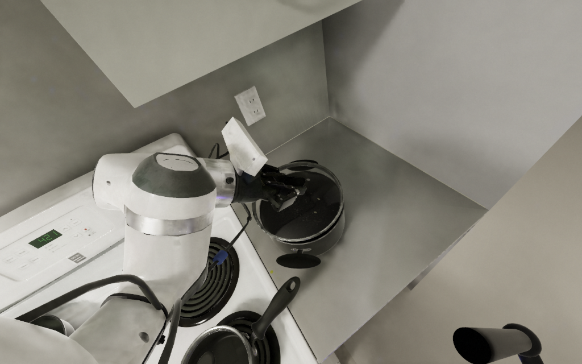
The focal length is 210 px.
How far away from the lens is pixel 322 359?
43.0cm

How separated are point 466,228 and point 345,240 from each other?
29.8 cm

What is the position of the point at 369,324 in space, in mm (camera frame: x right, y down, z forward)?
(439, 799, 1180)

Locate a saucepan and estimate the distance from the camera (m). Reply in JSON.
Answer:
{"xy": [280, 299], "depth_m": 0.418}

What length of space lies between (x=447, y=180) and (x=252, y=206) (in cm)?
55.2

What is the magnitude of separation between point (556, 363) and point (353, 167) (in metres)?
1.334

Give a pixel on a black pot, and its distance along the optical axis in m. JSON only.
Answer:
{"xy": [300, 254], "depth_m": 0.469}

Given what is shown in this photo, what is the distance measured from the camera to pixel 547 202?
1.378m

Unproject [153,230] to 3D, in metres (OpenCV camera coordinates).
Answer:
(-0.143, 0.051, 0.220)

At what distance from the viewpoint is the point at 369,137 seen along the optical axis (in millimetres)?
787

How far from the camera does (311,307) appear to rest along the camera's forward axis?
49.1cm

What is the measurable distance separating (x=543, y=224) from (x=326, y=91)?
5.326 feet

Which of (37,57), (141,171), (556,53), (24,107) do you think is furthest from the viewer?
(24,107)

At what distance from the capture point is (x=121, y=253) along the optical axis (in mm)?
618

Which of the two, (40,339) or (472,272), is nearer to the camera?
(40,339)

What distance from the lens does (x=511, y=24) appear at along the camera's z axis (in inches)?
13.23

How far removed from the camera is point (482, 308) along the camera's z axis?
3.675 feet

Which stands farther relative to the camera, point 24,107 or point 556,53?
point 24,107

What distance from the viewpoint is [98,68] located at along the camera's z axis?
460 millimetres
